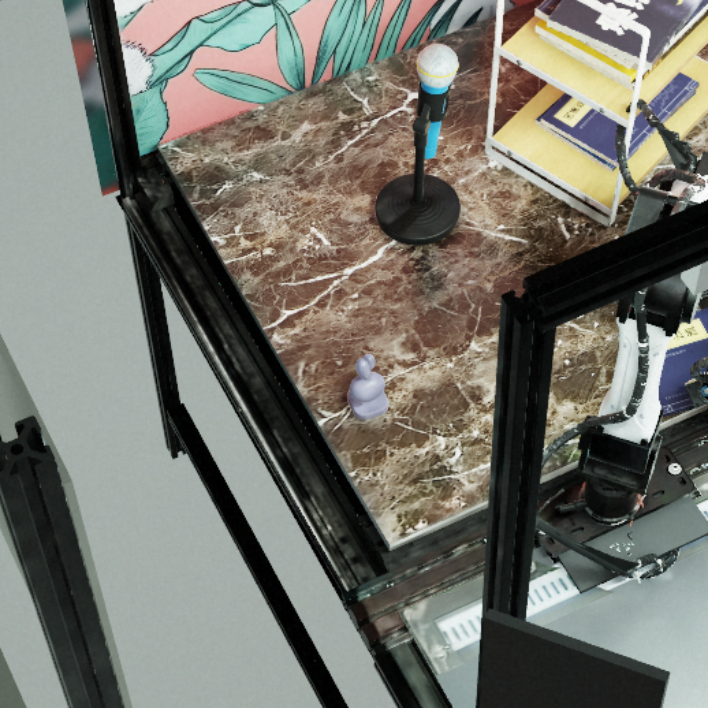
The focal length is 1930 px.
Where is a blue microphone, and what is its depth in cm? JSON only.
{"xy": [436, 56], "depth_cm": 237.3}
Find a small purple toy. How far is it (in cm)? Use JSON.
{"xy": [366, 402], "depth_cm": 239.0}
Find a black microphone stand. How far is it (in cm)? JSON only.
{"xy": [414, 204], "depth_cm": 254.2}
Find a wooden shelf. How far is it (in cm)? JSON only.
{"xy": [536, 55], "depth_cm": 243.6}
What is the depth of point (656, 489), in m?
2.297
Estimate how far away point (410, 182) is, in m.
2.574
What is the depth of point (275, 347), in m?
2.462
